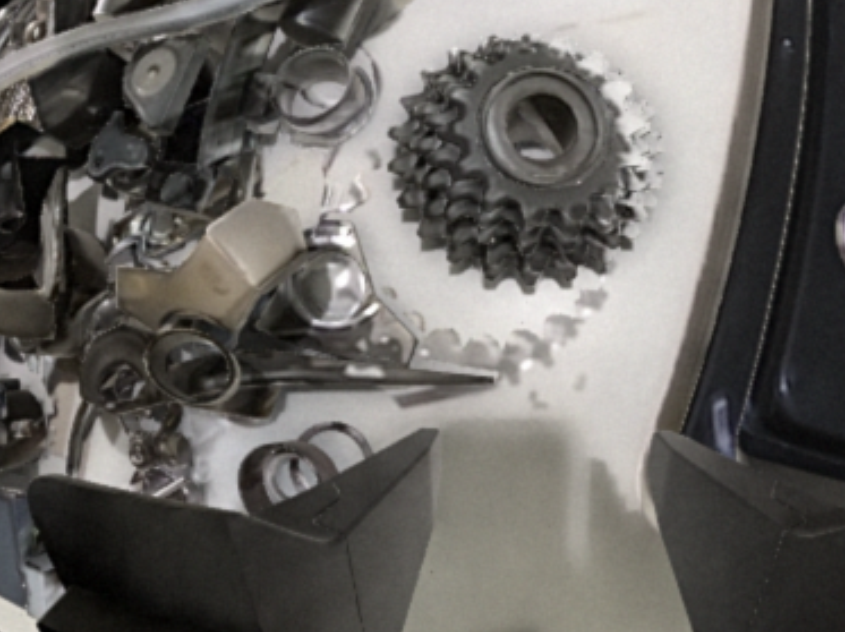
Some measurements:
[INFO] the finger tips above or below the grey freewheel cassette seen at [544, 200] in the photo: below
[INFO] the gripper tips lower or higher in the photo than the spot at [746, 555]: higher
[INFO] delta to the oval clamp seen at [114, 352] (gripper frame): 15.6 centimetres to the left, 0.4 centimetres up and 4.8 centimetres forward
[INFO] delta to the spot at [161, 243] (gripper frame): 14.5 centimetres to the left, 4.1 centimetres up and 7.4 centimetres forward
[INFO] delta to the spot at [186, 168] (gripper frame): 12.3 centimetres to the left, 6.8 centimetres up and 6.5 centimetres forward
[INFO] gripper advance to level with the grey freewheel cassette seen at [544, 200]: 5.5 centimetres
